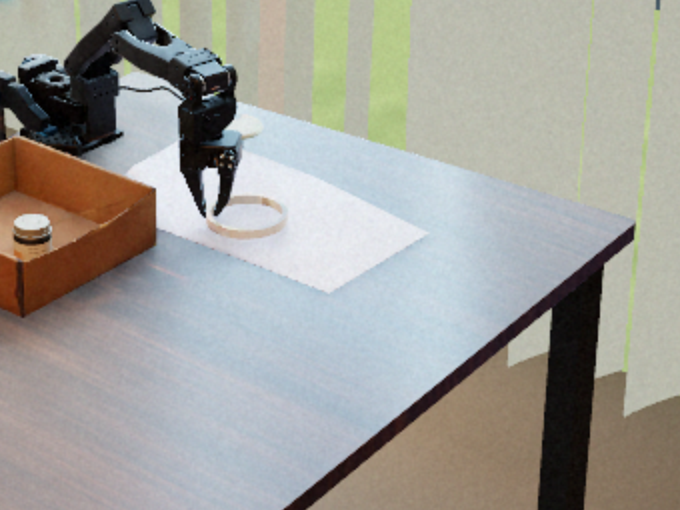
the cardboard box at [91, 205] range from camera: 2.68 m
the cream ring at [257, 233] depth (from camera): 2.64 m
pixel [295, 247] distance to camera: 2.65 m
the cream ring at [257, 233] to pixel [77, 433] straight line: 0.42 m
